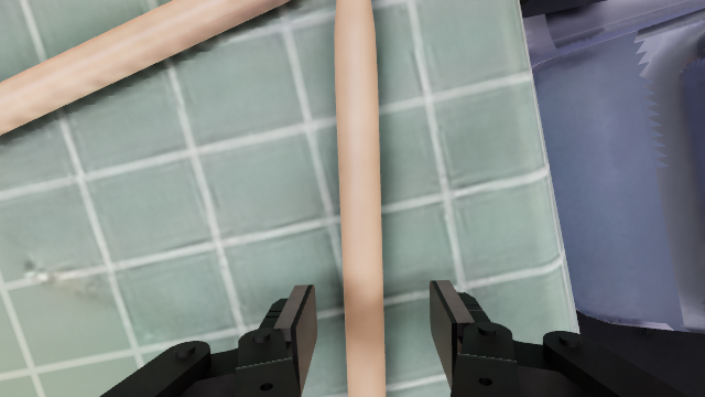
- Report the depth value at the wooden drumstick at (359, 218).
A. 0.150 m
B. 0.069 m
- A
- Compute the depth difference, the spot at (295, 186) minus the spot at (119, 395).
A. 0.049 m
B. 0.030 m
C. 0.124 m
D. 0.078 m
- D
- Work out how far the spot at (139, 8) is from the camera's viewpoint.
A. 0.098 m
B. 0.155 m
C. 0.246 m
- B
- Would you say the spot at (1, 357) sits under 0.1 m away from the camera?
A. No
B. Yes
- A
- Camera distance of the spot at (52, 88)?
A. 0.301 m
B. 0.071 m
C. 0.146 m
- C
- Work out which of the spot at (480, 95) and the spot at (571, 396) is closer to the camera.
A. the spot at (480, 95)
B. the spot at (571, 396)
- B
